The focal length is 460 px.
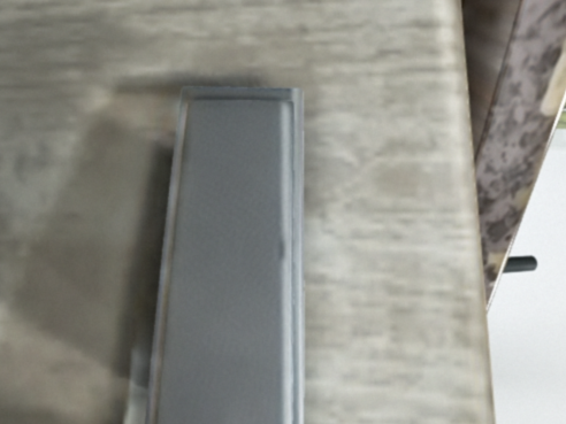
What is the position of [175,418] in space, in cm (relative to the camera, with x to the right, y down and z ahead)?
(-1.5, 2.9, 6.1)

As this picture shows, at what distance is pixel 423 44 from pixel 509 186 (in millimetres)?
43

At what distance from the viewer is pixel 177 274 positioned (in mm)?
69

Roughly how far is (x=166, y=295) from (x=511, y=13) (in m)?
0.092

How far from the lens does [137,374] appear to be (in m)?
0.083

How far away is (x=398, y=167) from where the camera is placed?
0.308 ft

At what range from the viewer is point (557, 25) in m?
0.101

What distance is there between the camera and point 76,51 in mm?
100

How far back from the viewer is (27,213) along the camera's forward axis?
91 millimetres

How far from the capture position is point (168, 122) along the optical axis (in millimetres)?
96

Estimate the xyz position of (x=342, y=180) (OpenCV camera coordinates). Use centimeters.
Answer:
(1.2, -0.6, 9.3)

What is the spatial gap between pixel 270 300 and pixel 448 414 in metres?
0.042

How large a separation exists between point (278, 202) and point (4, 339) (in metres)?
0.059

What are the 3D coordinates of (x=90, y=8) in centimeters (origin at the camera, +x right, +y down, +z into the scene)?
(-4.2, -4.3, 10.3)

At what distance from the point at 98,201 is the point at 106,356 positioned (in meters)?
0.030

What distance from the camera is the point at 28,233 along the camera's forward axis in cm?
9.0

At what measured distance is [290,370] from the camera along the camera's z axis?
64 mm
